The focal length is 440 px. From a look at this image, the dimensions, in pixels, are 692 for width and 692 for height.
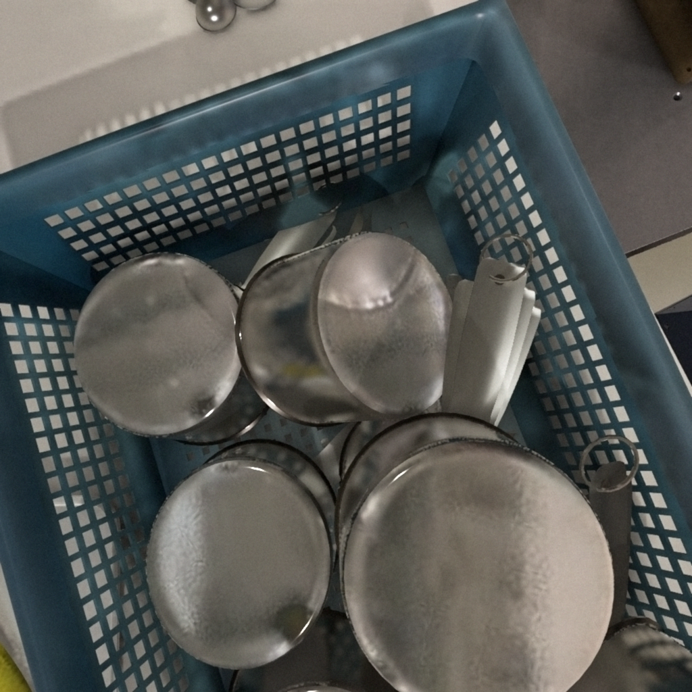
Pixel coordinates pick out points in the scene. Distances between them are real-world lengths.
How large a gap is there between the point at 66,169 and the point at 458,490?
0.616 ft

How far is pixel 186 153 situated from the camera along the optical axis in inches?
7.25

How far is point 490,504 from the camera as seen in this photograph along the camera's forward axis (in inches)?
4.98

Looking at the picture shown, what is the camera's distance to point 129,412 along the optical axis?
7.23 inches

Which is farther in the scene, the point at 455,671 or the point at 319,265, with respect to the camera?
the point at 319,265

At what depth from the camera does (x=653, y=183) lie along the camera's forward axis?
0.582 meters

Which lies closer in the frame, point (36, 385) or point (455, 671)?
point (455, 671)

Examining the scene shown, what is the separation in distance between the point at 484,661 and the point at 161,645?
0.151 m

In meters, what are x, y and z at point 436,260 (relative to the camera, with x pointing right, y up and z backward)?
(0.049, 0.046, -0.238)

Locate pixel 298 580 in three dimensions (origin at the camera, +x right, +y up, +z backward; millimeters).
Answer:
(-19, -93, -175)

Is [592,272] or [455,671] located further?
[592,272]

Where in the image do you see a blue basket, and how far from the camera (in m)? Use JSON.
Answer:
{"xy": [458, 53], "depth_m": 0.184}

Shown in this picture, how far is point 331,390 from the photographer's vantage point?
0.156m

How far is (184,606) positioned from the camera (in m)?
0.176

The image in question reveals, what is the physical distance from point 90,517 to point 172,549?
0.042m

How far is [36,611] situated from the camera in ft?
0.518

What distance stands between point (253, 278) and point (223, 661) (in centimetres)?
15.5

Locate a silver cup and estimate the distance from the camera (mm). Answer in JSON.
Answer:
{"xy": [455, 566], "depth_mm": 125}

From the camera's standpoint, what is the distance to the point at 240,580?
0.579 ft
